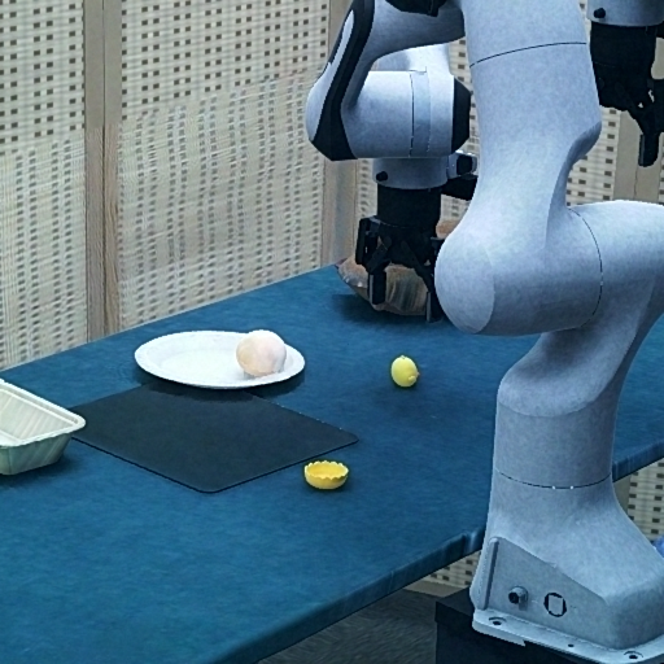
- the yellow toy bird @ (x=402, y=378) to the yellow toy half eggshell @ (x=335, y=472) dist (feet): 1.0
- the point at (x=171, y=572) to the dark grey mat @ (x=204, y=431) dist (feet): 1.2
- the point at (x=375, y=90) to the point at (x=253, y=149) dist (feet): 3.2
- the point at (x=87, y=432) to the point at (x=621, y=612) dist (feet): 2.5
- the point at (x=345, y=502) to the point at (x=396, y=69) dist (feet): 1.7
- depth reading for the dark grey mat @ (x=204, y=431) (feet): 8.3
